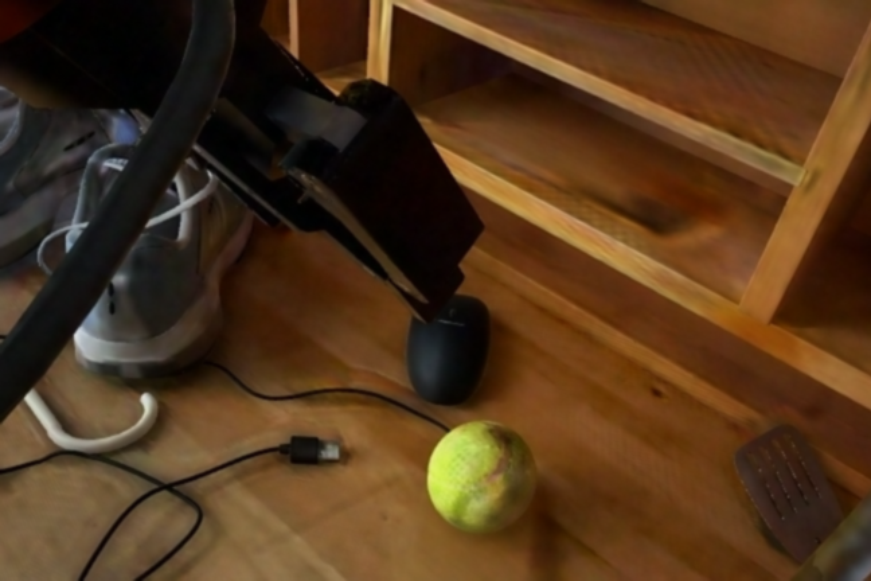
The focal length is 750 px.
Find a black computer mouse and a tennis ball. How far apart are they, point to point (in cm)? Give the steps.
Black computer mouse: pixel (456, 358), depth: about 51.2 cm
Tennis ball: pixel (498, 484), depth: about 40.7 cm
Difference across the image: about 6.6 cm
Depth difference = 51.2 - 40.7 = 10.5 cm
Distance = sqrt(difference across the image^2 + depth difference^2) = sqrt(6.6^2 + 10.5^2) = 12.4 cm
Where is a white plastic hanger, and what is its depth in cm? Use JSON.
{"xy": [125, 440], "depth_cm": 44.6}
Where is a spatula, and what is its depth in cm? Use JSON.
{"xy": [807, 531], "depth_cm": 46.9}
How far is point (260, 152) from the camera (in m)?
0.19
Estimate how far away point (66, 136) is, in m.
0.56
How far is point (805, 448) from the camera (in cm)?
51.1
